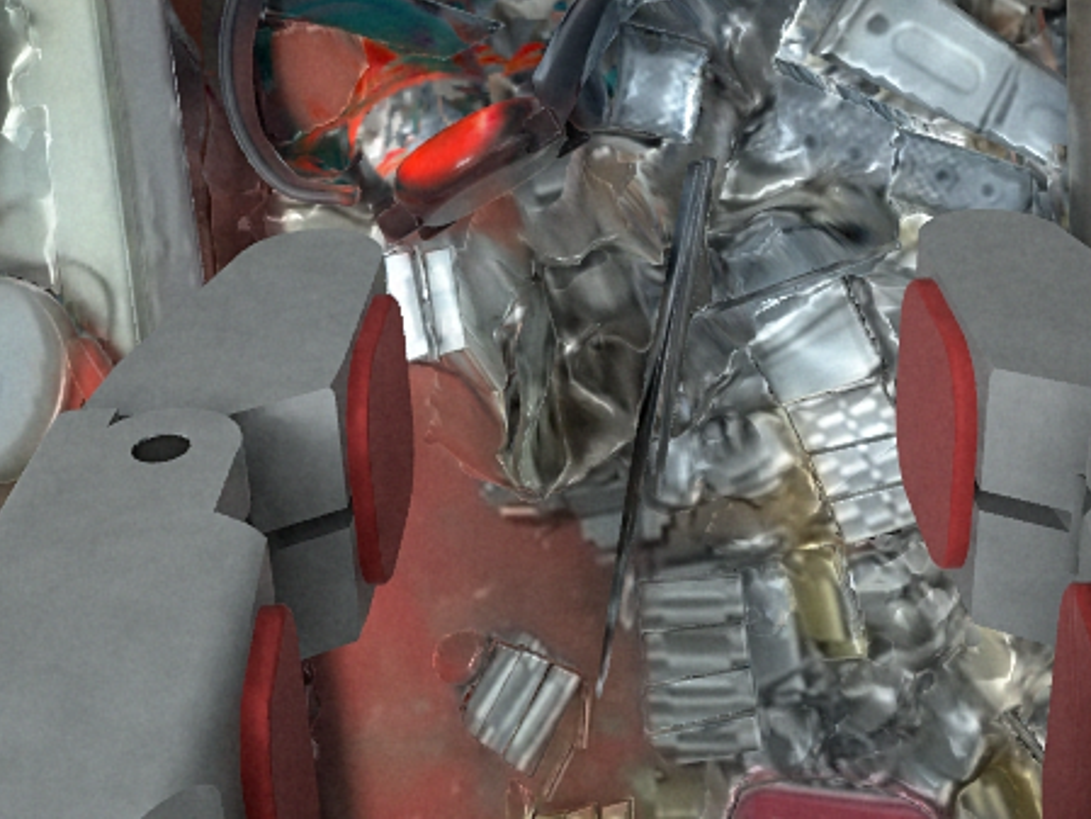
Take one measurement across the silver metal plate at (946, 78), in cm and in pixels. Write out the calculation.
True size ≈ 1.9 cm
Edge pixels: (930, 111), (976, 19)
Size in the image = √((976 - 930)² + (111 - 19)²) = 103 px
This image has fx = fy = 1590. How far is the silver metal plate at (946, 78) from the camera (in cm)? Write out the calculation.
Distance = focal length × true size / size in the image = 1590 × 1.9 / 103 = 29.3 cm
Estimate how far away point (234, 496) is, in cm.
15.7
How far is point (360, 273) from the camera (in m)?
0.200
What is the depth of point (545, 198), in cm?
32.1
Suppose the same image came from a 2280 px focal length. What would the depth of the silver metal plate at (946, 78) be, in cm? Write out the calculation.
Distance = focal length × true size / size in the image = 2280 × 1.9 / 103 = 42.1 cm
